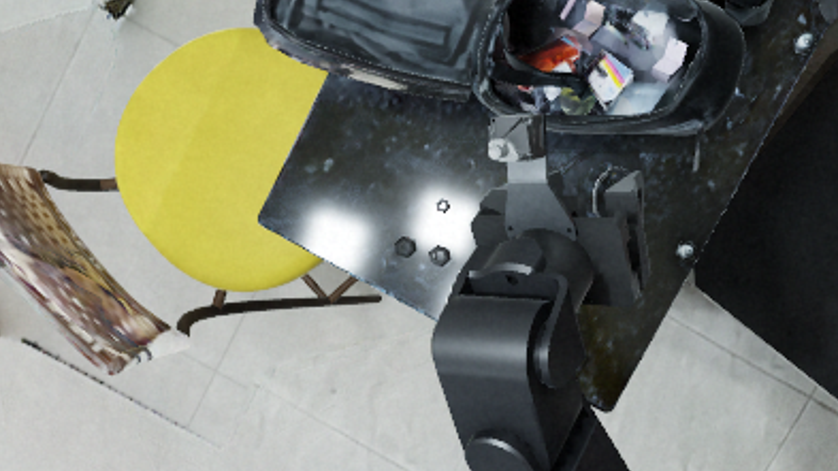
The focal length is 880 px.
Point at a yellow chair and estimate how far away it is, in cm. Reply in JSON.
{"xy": [246, 118], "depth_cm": 115.8}
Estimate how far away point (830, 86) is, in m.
1.60
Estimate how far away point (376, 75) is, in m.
0.74
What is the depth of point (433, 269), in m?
0.86
